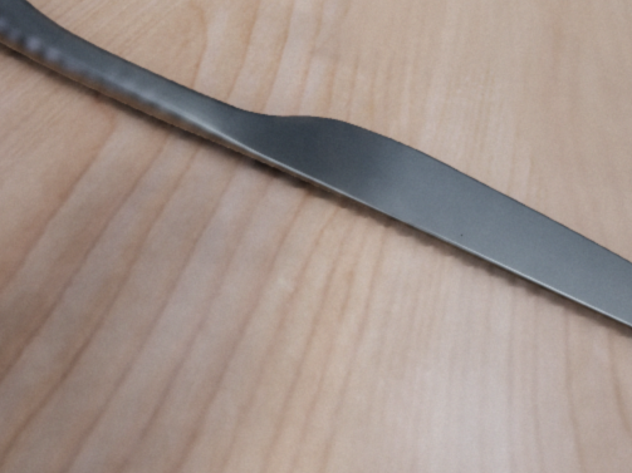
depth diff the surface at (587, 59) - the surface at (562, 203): 2.6 centimeters
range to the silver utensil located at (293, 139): 8.4 centimeters
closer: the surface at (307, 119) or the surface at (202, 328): The surface at (202, 328)
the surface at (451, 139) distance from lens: 8.7 centimeters
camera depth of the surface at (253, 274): 7.0 centimeters
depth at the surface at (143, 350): 6.3 centimeters
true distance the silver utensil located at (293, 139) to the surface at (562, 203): 5.8 centimeters
